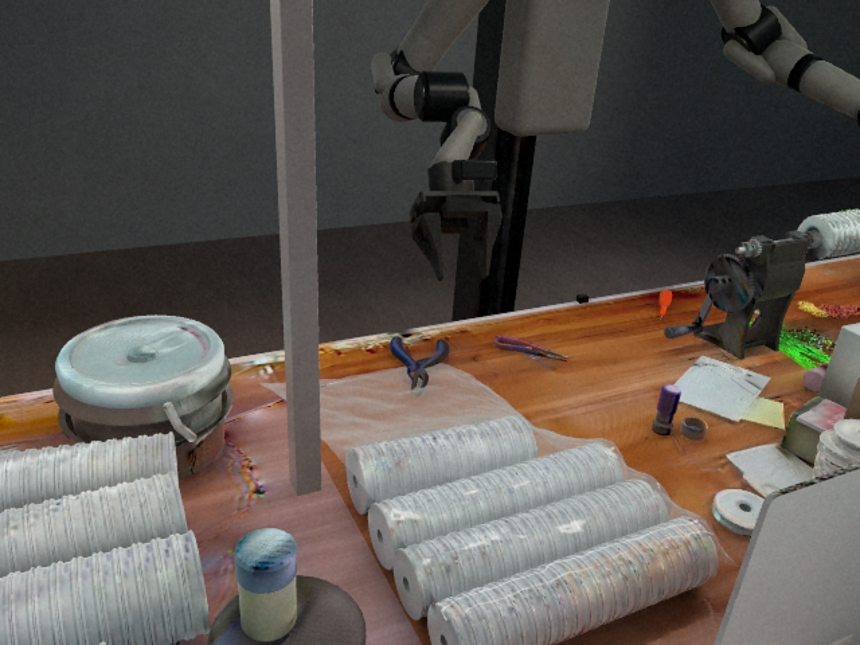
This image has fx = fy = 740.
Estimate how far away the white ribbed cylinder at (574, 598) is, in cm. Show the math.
Actual size ≈ 4.3 cm
Opposite edges: (568, 576), (583, 632)
Size in the image = √((583 − 568)² + (632 − 576)²) = 58 px
Depth = focal length × actual size ÷ size in the image = 740 × 4.3 ÷ 58 = 54.9 cm
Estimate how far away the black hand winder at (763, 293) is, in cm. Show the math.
Actual size ≈ 18.0 cm
Opposite edges: (729, 353), (800, 231)
Size in the image = √((800 − 729)² + (353 − 231)²) = 141 px
Depth = focal length × actual size ÷ size in the image = 740 × 18.0 ÷ 141 = 94.5 cm
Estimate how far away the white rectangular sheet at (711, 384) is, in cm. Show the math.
Actual size ≈ 8.8 cm
Opposite edges: (683, 374), (754, 400)
Size in the image = √((754 − 683)² + (400 − 374)²) = 76 px
Depth = focal length × actual size ÷ size in the image = 740 × 8.8 ÷ 76 = 85.7 cm
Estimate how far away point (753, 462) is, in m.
0.784
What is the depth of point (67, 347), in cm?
68.8
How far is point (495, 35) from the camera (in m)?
1.379
